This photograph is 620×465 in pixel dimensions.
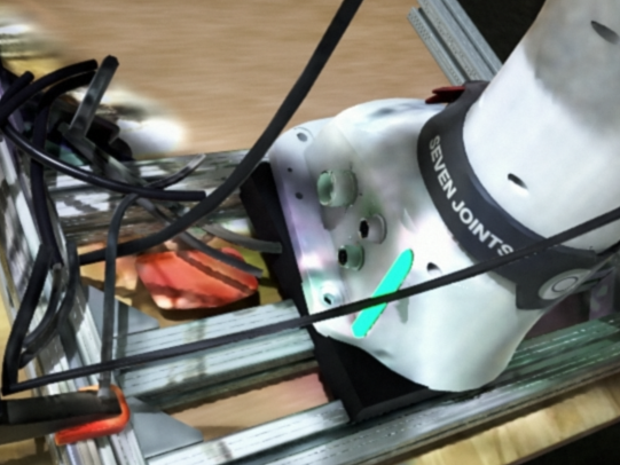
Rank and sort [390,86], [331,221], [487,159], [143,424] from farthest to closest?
1. [390,86]
2. [331,221]
3. [143,424]
4. [487,159]

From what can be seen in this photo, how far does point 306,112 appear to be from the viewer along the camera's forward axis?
717 millimetres

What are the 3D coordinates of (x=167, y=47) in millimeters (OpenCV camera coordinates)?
(-120, -156, 698)

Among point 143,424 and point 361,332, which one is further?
point 361,332

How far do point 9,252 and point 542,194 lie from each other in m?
0.302

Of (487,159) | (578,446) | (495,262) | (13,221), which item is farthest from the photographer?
(578,446)

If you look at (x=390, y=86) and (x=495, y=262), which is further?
(x=390, y=86)

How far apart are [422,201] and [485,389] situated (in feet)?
0.534

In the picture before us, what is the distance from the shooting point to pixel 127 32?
690 millimetres

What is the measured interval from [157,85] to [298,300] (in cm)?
23.8

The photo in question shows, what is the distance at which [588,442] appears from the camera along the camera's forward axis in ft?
5.647

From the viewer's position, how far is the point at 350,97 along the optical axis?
0.752 metres

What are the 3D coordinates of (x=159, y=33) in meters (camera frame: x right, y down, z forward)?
(-0.128, -0.170, 0.704)

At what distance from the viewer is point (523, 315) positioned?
1.583 feet

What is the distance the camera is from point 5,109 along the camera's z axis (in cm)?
48.0

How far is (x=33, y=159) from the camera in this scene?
49.0 cm

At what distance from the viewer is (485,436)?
1.930 feet

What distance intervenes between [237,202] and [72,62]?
0.182 meters

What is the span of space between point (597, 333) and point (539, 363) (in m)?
0.061

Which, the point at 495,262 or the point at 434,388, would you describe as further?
the point at 434,388

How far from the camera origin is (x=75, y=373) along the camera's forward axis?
1.343 ft

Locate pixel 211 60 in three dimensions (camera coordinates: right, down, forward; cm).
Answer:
(-8.5, -14.8, 71.0)

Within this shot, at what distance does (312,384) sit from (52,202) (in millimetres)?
207
